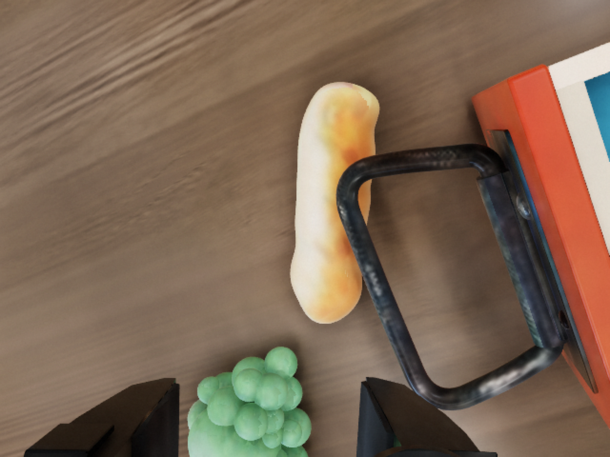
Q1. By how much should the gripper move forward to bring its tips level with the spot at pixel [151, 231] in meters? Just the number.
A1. 0.108

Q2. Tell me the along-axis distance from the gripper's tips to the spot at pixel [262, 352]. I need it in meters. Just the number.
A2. 0.109

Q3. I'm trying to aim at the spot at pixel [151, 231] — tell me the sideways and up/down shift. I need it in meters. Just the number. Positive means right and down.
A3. [-0.066, -0.049]

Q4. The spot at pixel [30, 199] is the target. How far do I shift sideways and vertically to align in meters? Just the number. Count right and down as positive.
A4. [-0.131, -0.066]

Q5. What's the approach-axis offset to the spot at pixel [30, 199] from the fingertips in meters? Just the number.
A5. 0.119

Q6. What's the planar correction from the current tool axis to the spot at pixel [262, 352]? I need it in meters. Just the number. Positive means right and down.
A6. [-0.011, 0.010]

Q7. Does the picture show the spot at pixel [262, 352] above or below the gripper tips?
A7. above

